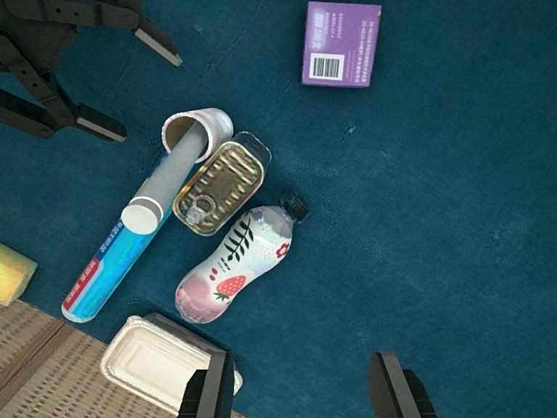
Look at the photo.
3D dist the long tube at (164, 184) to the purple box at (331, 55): 21.2 cm.
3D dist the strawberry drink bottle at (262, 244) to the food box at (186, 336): 21.7 cm.
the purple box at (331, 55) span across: 7.0 cm.
